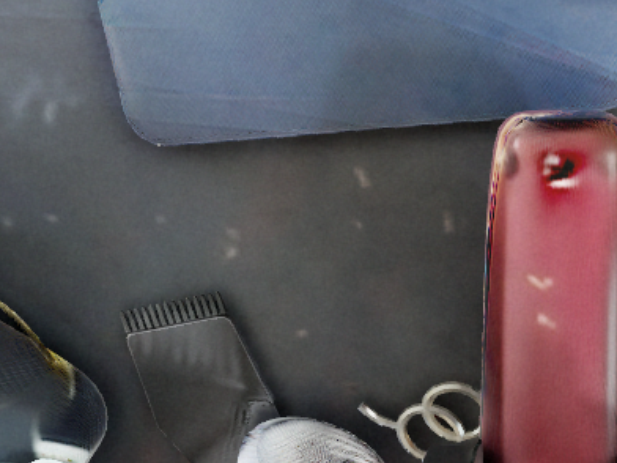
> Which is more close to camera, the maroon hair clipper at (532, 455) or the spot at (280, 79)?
The maroon hair clipper at (532, 455).
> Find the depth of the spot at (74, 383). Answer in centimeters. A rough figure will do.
30 cm.
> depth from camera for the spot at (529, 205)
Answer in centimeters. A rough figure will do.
19 cm.
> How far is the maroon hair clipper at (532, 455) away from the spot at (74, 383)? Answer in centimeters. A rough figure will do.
18 cm.
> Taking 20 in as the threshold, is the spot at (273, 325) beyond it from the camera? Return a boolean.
False
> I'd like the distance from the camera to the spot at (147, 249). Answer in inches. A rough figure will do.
12 in.
